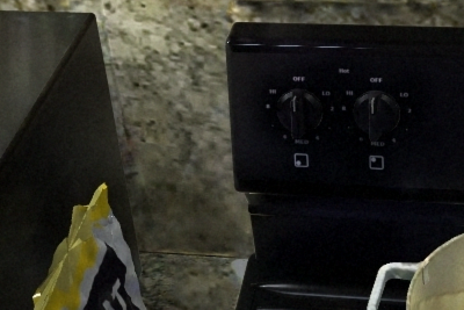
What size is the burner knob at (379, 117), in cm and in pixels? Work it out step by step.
Actual span ≈ 4.4 cm
Endpoints: (361, 95), (391, 130)
Apparent span = √((391 − 361)² + (130 − 95)²) = 46 px
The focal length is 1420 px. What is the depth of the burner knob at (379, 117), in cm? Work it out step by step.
Depth = focal length × actual span ÷ apparent span = 1420 × 4.4 ÷ 46 = 135.8 cm
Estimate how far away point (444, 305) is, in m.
1.336
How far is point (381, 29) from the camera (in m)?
1.317
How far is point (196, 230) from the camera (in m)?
1.585
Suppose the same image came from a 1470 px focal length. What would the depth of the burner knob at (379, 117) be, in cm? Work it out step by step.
Depth = focal length × actual span ÷ apparent span = 1470 × 4.4 ÷ 46 = 140.6 cm
